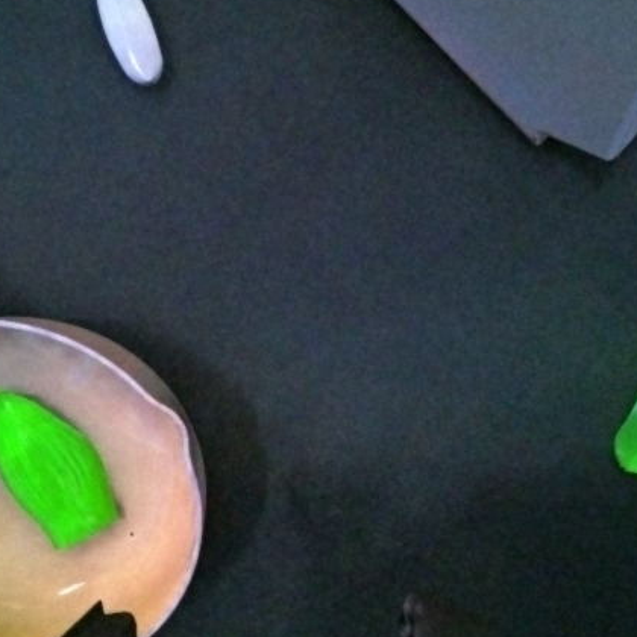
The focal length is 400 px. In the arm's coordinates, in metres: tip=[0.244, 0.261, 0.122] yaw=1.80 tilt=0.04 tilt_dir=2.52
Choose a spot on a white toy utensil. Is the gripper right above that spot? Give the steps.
White toy utensil: pixel (131, 43)
Going straight down, the gripper lands at: (277, 464)
Error right in the image ≈ -0.042 m
Error up in the image ≈ 0.137 m
Image right, in the arm's axes = (cos(yaw), sin(yaw)) = (cos(1.80), sin(1.80)) = (-0.227, 0.974)
Image up, in the arm's axes = (-sin(yaw), cos(yaw)) = (-0.974, -0.227)
Move = error right × image right + error up × image up = -0.042 × (-0.227, 0.974) + 0.137 × (-0.974, -0.227) = (-0.124, -0.072) m
Goal = tip + move = (0.244, 0.261) + (-0.124, -0.072) = (0.120, 0.189) m
Length of the move = √((-0.124)² + (-0.072)²) = 0.143 m
Lined up (within 0.02 m)? 0.143 ≥ 0.02, so no
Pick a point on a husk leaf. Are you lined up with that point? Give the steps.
Husk leaf: pixel (28, 454)
Going straight down, the gripper lands at: (277, 464)
Error right in the image ≈ -0.083 m
Error up in the image ≈ 0.011 m
Image right, in the arm's axes = (cos(yaw), sin(yaw)) = (cos(1.80), sin(1.80)) = (-0.227, 0.974)
Image up, in the arm's axes = (-sin(yaw), cos(yaw)) = (-0.974, -0.227)
Move = error right × image right + error up × image up = -0.083 × (-0.227, 0.974) + 0.011 × (-0.974, -0.227) = (0.008, -0.083) m
Goal = tip + move = (0.244, 0.261) + (0.008, -0.083) = (0.252, 0.178) m
Length of the move = √(0.008² + (-0.083)²) = 0.083 m
Lined up (within 0.02 m)? 0.083 ≥ 0.02, so no
